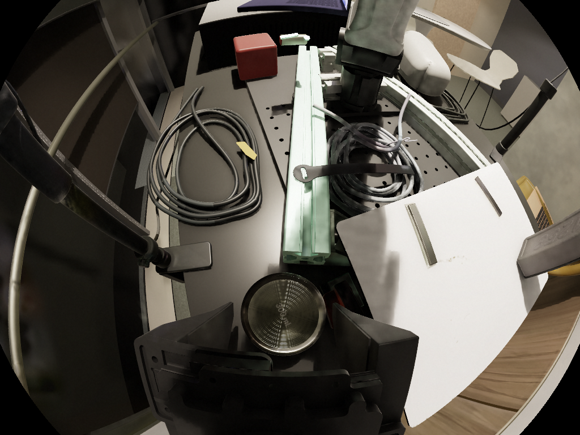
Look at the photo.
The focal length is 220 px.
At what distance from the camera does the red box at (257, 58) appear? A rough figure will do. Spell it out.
thirty-one centimetres
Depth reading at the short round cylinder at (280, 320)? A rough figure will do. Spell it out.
thirteen centimetres
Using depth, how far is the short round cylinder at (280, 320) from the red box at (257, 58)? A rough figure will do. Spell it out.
thirty-nine centimetres
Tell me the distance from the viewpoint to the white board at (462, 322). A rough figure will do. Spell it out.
fourteen centimetres
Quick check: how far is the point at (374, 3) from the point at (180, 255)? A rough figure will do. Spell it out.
thirty centimetres
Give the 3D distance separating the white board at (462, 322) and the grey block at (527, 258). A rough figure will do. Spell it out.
thirteen centimetres
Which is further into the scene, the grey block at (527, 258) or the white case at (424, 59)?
the white case
